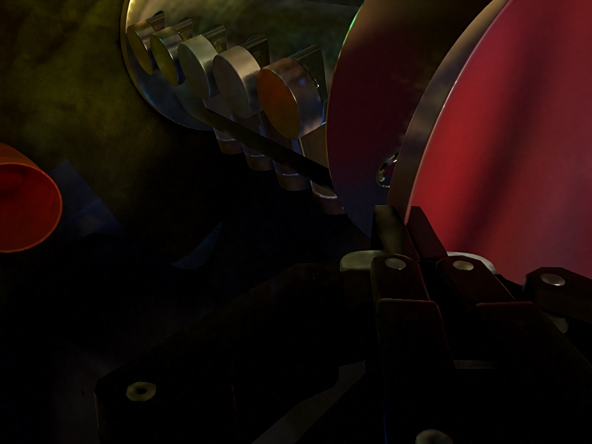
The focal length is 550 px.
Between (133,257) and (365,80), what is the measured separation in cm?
40.8

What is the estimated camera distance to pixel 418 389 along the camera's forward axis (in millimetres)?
81

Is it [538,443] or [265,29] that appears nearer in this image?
[538,443]

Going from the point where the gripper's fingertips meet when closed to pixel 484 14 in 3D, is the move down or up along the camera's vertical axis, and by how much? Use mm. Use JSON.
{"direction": "up", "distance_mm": 65}

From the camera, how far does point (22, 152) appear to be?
512 millimetres

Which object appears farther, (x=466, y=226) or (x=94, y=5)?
(x=94, y=5)

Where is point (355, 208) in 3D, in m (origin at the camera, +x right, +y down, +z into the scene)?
(0.033, -0.008, 0.307)

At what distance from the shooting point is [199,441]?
0.261 feet

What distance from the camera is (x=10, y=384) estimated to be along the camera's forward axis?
23.31 inches

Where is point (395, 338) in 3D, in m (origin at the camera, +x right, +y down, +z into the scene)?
(0.017, 0.020, 0.093)

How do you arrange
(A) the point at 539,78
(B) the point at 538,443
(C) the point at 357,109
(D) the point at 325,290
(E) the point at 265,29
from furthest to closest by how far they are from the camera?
(E) the point at 265,29
(C) the point at 357,109
(A) the point at 539,78
(D) the point at 325,290
(B) the point at 538,443

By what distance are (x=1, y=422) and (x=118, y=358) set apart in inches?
5.99

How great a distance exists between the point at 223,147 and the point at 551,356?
18.93 inches

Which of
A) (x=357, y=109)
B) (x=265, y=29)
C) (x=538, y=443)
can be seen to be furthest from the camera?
(x=265, y=29)

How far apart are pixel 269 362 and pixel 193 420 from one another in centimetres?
2.9

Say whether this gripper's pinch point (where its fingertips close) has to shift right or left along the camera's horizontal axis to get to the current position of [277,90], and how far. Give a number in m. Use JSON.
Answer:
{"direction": "left", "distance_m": 0.040}

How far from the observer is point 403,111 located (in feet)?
0.947

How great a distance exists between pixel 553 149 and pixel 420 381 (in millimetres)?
164

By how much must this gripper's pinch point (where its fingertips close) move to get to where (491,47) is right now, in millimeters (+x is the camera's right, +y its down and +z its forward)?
(33, -61, 5)

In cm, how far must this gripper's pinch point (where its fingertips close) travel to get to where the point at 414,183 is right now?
2.6

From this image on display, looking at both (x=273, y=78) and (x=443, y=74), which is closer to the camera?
(x=443, y=74)

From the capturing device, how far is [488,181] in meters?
0.200

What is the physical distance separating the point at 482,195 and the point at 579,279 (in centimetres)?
8.3

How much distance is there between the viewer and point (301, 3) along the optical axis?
33.9 centimetres

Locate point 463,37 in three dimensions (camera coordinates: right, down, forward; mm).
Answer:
(50, -55, 162)

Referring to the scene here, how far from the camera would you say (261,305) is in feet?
0.356

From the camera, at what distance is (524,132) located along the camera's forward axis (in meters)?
0.201
